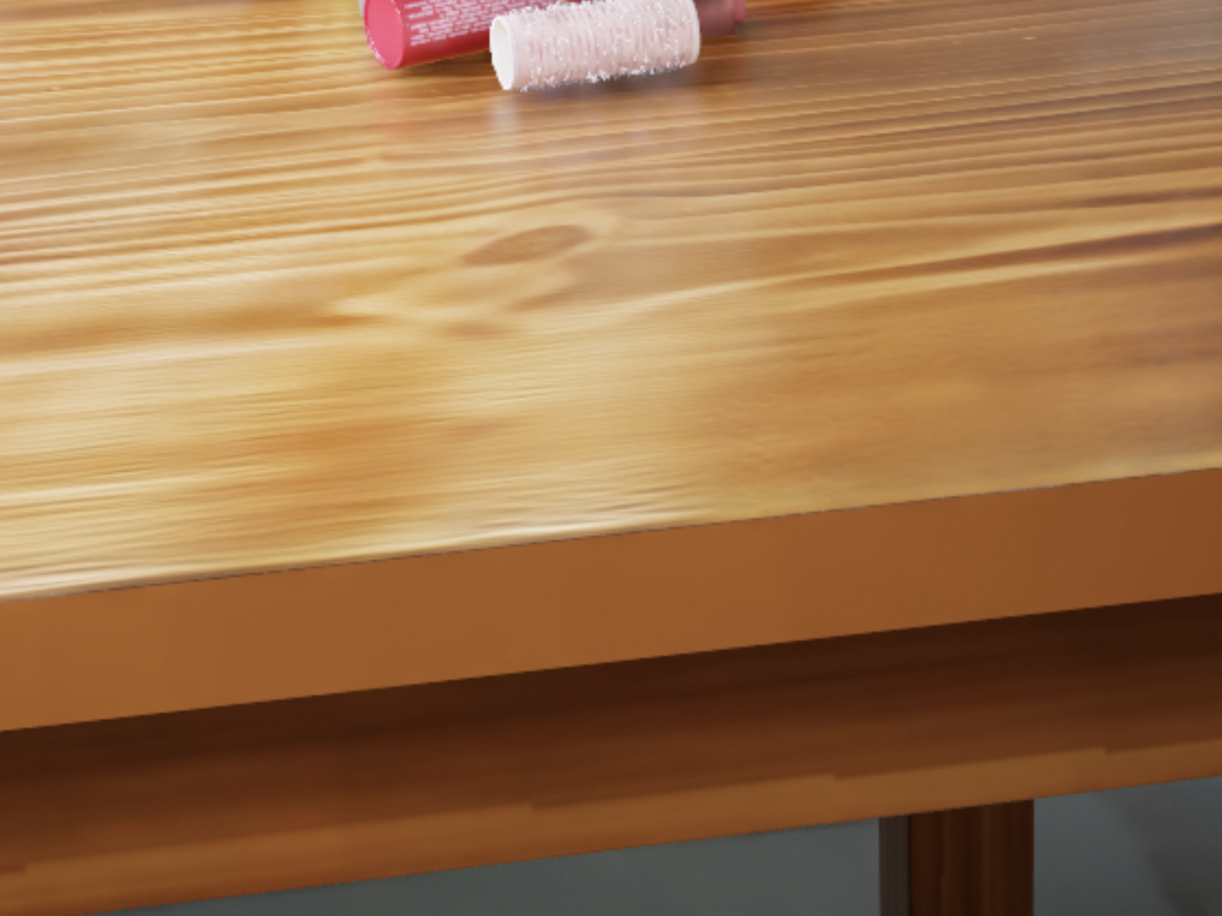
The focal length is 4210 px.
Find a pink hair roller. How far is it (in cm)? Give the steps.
Position in the image: (534, 51)
Edge pixels: (492, 53), (699, 25)
Size in the image = sqrt((699 - 492)^2 + (53 - 25)^2) = 209 px
True size ≈ 7.6 cm
Depth = focal length * true size / size in the image = 4210 * 7.6 / 209 = 153.1 cm
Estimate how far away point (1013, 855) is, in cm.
227.4
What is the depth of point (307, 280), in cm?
136.4
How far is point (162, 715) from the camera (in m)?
1.247
